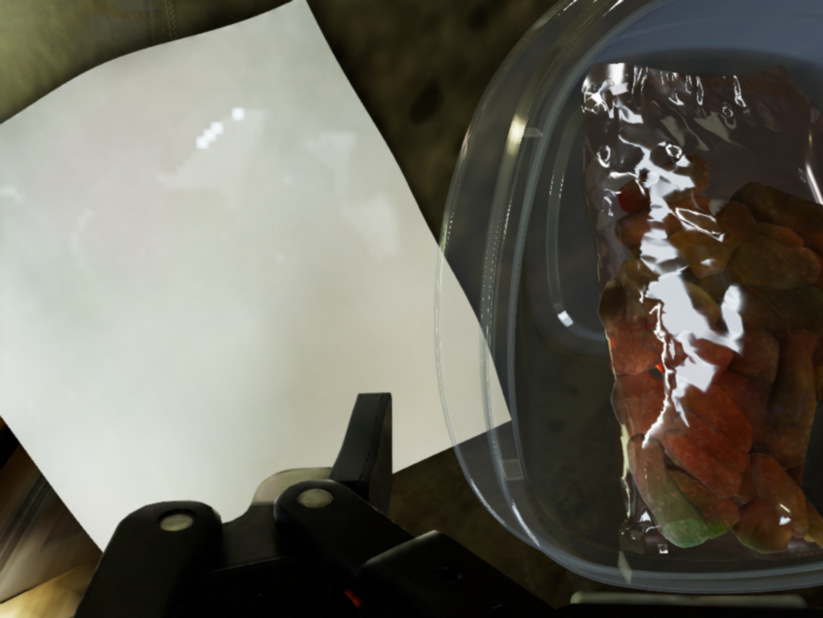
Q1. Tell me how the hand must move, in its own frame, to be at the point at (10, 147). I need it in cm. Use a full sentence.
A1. The gripper-frame move from the fingertips to the point at (10, 147) is 15.5 cm to the left, 4.8 cm up and 7.0 cm forward.

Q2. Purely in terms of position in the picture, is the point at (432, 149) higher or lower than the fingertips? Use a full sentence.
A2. In the picture, the point at (432, 149) appears higher than the fingertips.

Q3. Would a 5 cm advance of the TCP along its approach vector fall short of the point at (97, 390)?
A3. yes

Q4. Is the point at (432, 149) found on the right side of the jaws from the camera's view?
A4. no

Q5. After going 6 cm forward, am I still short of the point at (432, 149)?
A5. yes

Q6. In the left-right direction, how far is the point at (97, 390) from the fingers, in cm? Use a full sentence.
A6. To line the gripper up with the point at (97, 390), it needs to move 14.6 cm to the left.

